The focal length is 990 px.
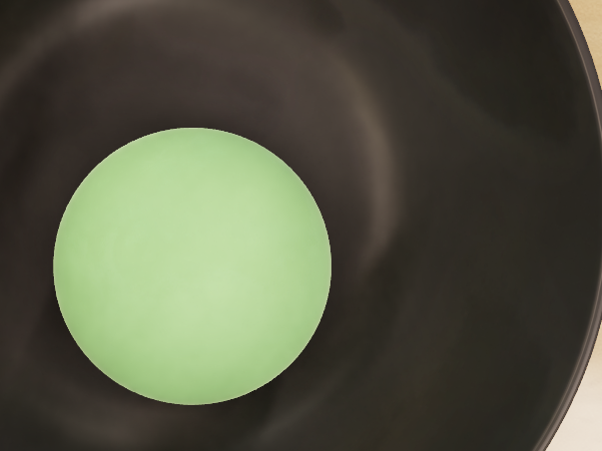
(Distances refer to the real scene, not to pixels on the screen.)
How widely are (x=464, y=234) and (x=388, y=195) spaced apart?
2.4cm

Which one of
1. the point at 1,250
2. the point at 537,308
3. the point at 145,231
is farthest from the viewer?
the point at 1,250

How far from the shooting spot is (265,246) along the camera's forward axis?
19.1 centimetres

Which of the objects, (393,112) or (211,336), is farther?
(393,112)

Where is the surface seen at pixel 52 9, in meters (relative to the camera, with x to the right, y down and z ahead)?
(-0.059, -0.051, 0.234)

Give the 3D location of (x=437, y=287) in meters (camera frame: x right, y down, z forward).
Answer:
(0.033, 0.015, 0.236)

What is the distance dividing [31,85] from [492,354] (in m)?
0.12

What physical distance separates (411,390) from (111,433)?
0.07 meters

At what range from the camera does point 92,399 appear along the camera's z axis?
9.25 inches

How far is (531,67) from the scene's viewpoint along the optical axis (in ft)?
0.68

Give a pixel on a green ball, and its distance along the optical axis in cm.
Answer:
(205, 320), 18.7 cm

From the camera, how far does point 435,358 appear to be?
0.749ft

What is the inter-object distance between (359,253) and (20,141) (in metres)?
0.09

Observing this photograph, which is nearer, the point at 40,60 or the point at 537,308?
the point at 537,308

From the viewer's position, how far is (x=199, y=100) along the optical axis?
24.4 cm

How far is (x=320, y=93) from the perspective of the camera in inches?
9.72

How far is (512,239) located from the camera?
0.723 feet

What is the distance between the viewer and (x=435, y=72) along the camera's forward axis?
23.2cm
